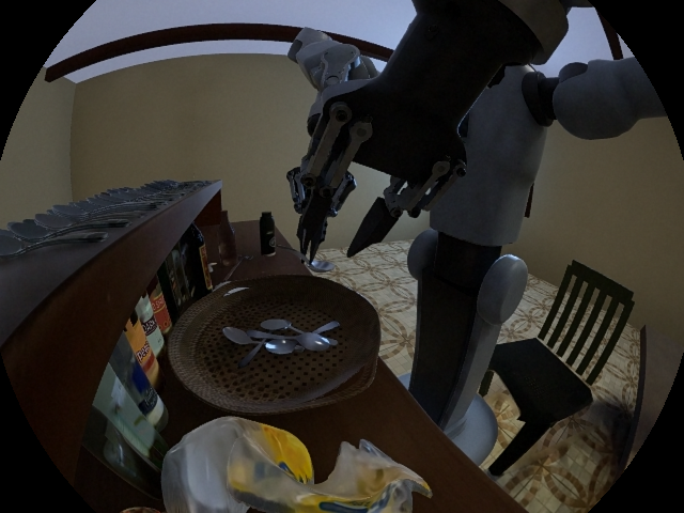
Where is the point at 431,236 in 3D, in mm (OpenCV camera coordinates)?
(208, -46, 545)

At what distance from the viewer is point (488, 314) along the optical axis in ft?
1.261

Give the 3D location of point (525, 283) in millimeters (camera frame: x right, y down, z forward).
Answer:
(375, 56, 400)

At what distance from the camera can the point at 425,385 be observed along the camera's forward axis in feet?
2.113

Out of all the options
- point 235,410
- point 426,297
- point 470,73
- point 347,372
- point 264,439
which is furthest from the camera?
point 426,297

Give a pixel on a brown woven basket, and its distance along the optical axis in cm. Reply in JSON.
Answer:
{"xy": [190, 356], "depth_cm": 40.8}

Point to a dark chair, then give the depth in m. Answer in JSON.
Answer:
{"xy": [533, 394], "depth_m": 0.630}

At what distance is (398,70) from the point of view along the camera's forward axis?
8.6 centimetres

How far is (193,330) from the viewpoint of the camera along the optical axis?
0.481 meters

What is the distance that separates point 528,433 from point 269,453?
3.122 feet

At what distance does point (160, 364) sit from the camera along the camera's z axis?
14.49 inches

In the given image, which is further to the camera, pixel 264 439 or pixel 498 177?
pixel 498 177

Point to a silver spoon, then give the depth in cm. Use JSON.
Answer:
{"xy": [276, 343], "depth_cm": 48.2}

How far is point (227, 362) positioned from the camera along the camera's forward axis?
0.432 metres

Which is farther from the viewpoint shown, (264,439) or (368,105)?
(264,439)

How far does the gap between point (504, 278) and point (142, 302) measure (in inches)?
25.49

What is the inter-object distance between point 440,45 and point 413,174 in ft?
0.252

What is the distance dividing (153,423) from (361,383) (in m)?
0.346

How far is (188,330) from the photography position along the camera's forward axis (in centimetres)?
46.7

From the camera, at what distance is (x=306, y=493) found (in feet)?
0.483
